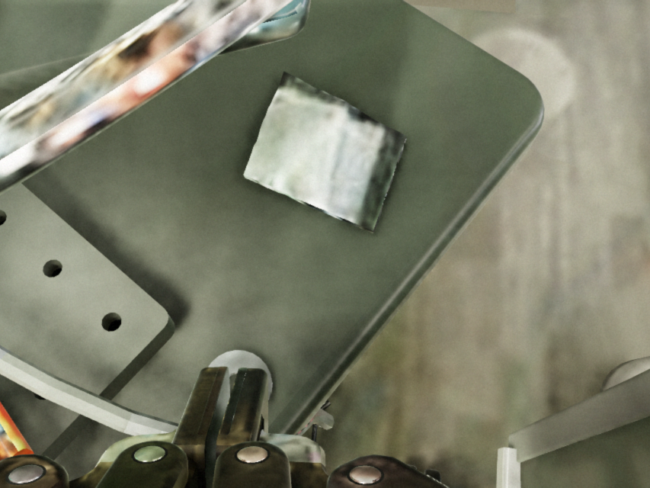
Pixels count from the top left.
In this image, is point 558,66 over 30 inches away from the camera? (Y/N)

Y

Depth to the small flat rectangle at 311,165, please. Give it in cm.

approximately 22.5 centimeters

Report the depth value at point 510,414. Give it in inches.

approximately 43.0 inches

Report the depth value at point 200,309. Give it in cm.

approximately 20.9 centimeters

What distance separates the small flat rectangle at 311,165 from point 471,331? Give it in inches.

approximately 38.1 inches

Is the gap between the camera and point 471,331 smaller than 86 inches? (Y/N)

Y

